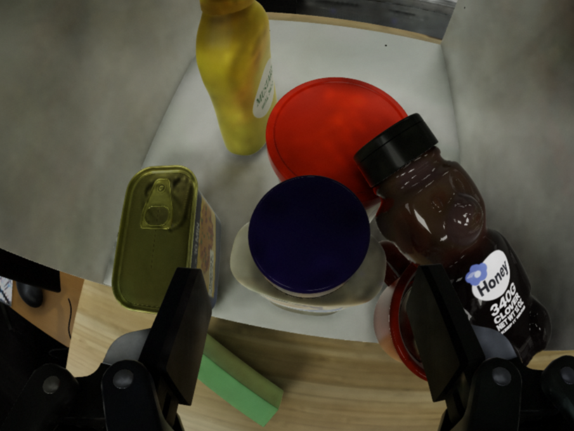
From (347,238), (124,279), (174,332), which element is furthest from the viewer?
(124,279)

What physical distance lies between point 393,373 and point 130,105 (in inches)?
14.12

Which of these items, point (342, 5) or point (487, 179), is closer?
point (487, 179)

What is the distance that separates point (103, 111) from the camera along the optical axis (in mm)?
222

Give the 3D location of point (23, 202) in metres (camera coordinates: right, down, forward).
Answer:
(-0.177, -0.004, 0.156)

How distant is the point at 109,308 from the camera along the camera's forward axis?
291 millimetres

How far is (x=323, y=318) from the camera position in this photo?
246 millimetres

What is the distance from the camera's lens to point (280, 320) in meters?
0.247

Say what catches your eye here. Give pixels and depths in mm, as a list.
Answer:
- mustard bottle (218,53): 185 mm

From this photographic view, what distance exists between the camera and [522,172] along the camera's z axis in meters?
0.176

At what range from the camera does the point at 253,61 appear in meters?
0.203

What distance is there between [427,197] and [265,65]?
177 millimetres

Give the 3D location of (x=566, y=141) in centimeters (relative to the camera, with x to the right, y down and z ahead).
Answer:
(16.5, -4.0, 12.7)

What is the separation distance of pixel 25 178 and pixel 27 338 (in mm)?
1810

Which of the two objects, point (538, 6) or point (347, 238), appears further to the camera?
point (538, 6)

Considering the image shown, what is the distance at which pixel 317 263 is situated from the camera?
0.095 meters

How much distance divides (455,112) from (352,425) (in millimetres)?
353

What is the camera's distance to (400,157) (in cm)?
12.2
